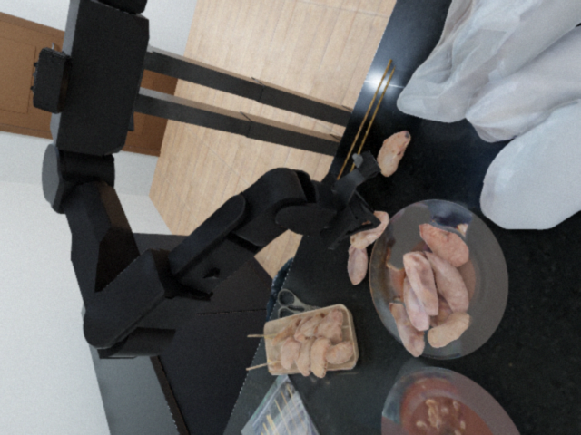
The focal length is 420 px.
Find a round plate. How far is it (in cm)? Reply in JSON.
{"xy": [482, 249], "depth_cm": 57.3}
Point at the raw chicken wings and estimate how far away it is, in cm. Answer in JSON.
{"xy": [301, 354], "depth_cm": 83.1}
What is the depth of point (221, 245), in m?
0.566
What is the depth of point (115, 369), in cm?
191.2
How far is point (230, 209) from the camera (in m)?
0.567
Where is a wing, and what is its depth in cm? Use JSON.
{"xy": [367, 236], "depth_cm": 68.4}
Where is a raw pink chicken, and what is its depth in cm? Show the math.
Position in the image: (451, 250)
Opposite edges: (418, 226), (468, 258)
Span in pixels = √((468 - 418)² + (258 - 226)²) = 59 px
Actual span ≈ 8.7 cm
Distance from the camera = focal length · actual span / span in pixels = 420 · 8.7 / 59 = 61.9 cm
